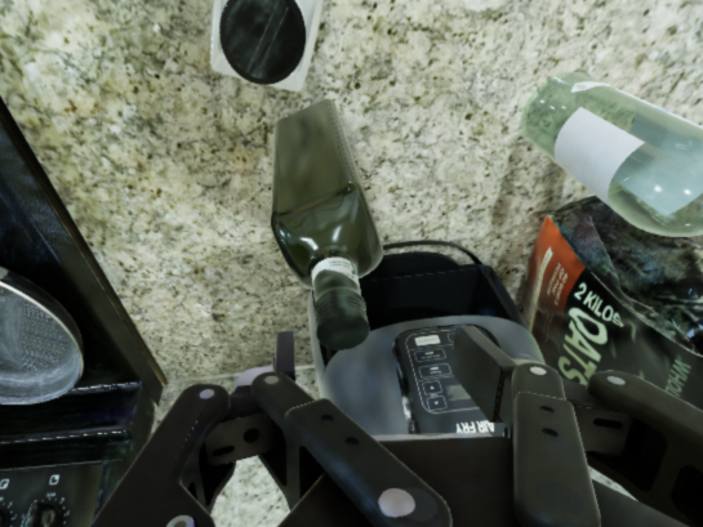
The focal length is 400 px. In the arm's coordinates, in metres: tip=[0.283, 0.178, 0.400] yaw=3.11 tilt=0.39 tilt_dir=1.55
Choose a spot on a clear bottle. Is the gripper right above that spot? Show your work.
Clear bottle: at (623, 130)
Where the gripper would land: (316, 98)
Error right in the picture ≈ 0.238 m
Error up in the picture ≈ 0.007 m, after correcting for the viewing angle (in raw pixels, the point is below the landing spot)
Picture right, in the arm's axes = (cos(yaw), sin(yaw)) = (cos(3.11), sin(3.11)) = (-1.000, 0.032)
Picture up, in the arm's axes = (-sin(yaw), cos(yaw)) = (-0.032, -1.000)
Move = error right * picture right + error up * picture up = 0.238 * (-1.000, 0.032) + 0.007 * (-0.032, -1.000) = (-0.238, 0.001) m
New position = tip + move = (0.283, 0.178) + (-0.238, 0.001) = (0.045, 0.179) m
Distance to move = sqrt((-0.238)^2 + 0.001^2) = 0.238 m
Lined up (within 0.02 m)? 0.238 >= 0.02, so no
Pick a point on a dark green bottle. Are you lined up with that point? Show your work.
Dark green bottle: at (347, 248)
Where the gripper would land: (316, 98)
Error right in the picture ≈ 0.006 m
Error up in the picture ≈ -0.029 m
Picture right, in the arm's axes = (cos(yaw), sin(yaw)) = (cos(3.11), sin(3.11)) = (-1.000, 0.032)
Picture up, in the arm's axes = (-sin(yaw), cos(yaw)) = (-0.032, -1.000)
Move = error right * picture right + error up * picture up = 0.006 * (-1.000, 0.032) + (-0.029) * (-0.032, -1.000) = (-0.005, 0.029) m
New position = tip + move = (0.283, 0.178) + (-0.005, 0.029) = (0.278, 0.207) m
Distance to move = sqrt((-0.005)^2 + 0.029^2) = 0.029 m
Lined up (within 0.02 m)? 0.029 >= 0.02, so no
